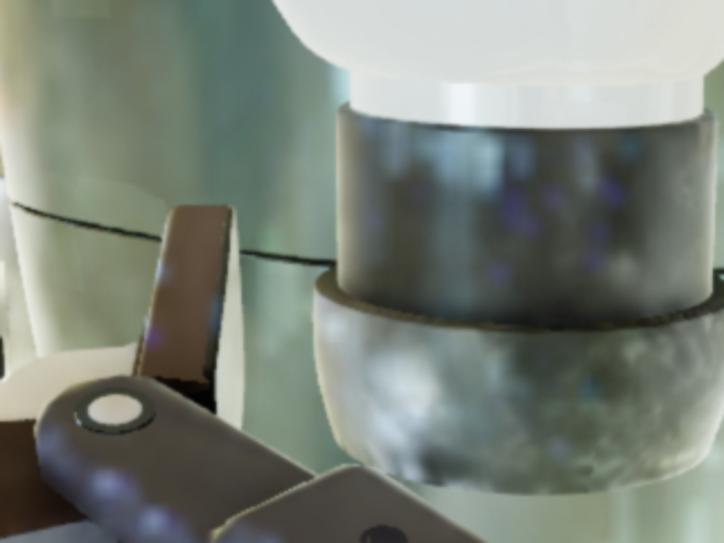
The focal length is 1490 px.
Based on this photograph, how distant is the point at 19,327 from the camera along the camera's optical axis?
49.7 centimetres

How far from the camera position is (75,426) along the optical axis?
0.109m

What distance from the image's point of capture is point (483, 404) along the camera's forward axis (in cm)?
16.6

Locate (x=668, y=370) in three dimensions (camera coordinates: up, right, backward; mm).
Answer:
(-11, 35, -168)

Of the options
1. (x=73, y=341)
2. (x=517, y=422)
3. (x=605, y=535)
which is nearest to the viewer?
(x=517, y=422)

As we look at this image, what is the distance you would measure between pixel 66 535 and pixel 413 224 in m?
0.072

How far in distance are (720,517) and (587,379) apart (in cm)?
15.7

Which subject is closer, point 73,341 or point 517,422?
point 517,422

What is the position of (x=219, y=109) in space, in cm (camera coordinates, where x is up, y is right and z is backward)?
(3.3, -2.9, -30.5)

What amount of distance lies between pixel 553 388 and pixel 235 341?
38 millimetres

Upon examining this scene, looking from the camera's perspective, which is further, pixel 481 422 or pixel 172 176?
pixel 172 176

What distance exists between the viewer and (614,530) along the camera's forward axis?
30.4 cm

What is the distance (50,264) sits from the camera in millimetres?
365

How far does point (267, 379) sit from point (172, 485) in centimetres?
21.6

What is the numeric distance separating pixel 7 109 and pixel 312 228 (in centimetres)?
10.7

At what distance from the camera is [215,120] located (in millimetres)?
307

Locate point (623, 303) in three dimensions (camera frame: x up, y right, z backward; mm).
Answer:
(-4, 29, -168)

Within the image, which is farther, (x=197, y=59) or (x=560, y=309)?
(x=197, y=59)

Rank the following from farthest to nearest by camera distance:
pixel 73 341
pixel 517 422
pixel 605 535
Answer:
pixel 73 341 > pixel 605 535 > pixel 517 422

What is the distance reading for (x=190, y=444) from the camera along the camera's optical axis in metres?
0.107

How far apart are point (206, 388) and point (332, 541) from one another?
33mm

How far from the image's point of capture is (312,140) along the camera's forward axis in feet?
0.965

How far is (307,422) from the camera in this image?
315 mm
